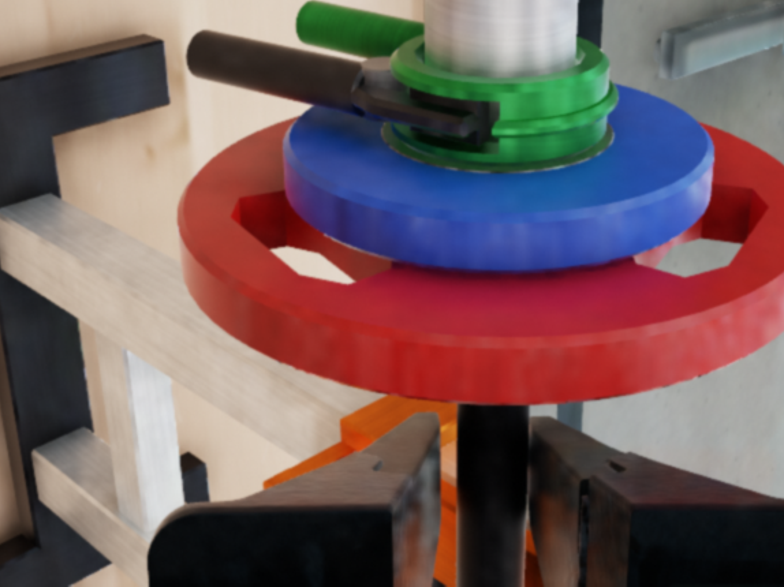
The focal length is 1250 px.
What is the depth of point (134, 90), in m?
0.393
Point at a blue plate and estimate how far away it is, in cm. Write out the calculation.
Pixel: (622, 202)
Opposite edges: (287, 199), (712, 168)
Span in pixels = √((712 − 287)² + (199 − 168)²) = 426 px
True span ≈ 5.9 cm
Distance = focal length × true span ÷ span in pixels = 1250 × 5.9 ÷ 426 = 17.3 cm
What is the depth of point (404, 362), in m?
0.149
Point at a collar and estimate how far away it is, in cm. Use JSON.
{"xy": [538, 108], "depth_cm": 16.9}
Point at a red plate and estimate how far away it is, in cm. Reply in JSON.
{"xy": [777, 221], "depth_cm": 17.8}
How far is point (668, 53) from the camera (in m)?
2.044
